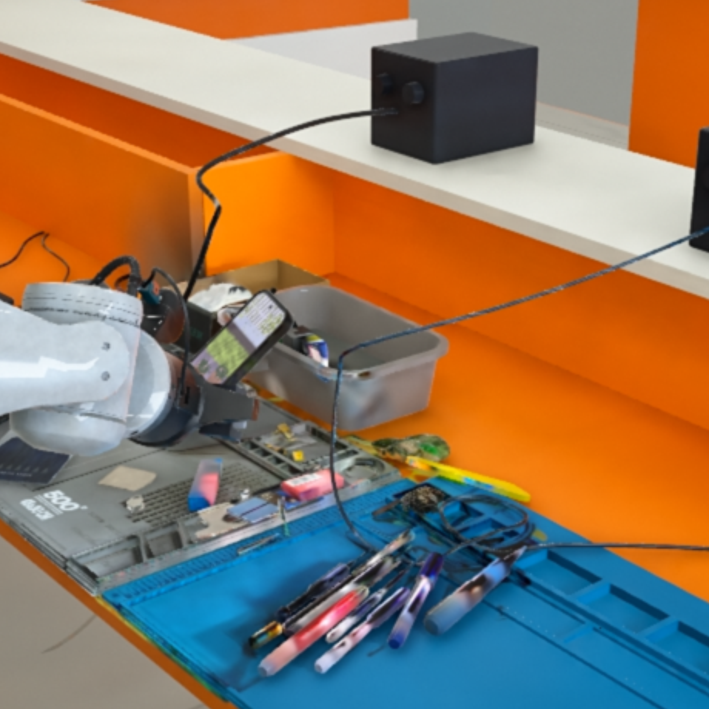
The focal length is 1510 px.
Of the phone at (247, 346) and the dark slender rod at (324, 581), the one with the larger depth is the phone.
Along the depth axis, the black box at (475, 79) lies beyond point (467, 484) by 1 ft.
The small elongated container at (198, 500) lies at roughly 4 ft from the camera.
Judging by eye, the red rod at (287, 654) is 3 ft from the camera.
